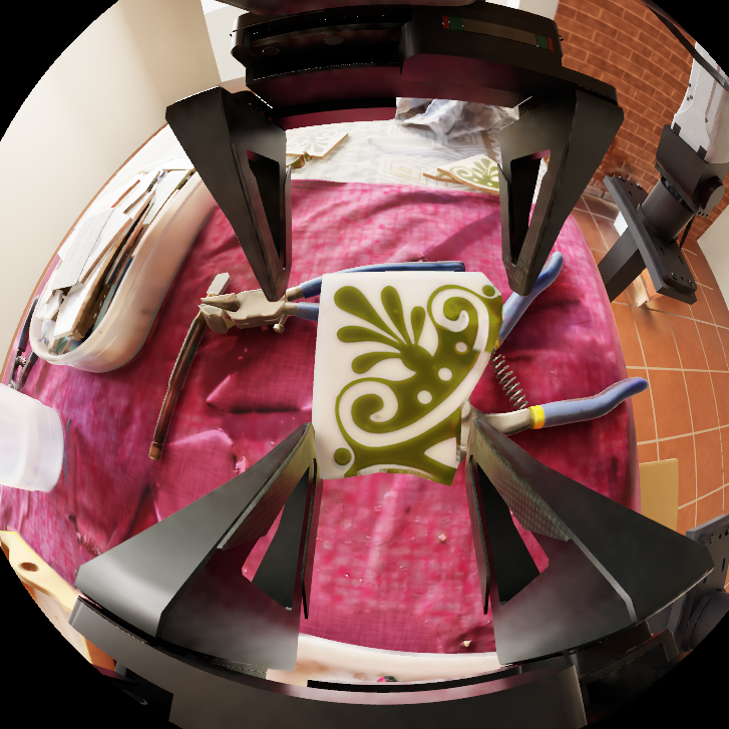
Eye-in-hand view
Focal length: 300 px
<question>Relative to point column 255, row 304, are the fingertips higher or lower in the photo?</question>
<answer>lower</answer>
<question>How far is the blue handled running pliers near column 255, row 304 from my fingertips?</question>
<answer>5.6 in</answer>
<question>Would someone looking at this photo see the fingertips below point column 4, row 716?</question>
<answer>no</answer>
